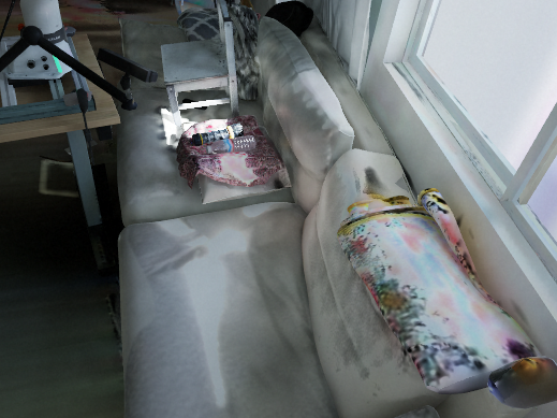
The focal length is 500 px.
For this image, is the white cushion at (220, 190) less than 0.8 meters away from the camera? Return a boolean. false
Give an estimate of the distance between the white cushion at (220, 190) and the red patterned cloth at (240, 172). approximately 0.10 meters
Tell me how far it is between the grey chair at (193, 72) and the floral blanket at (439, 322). approximately 1.41 meters
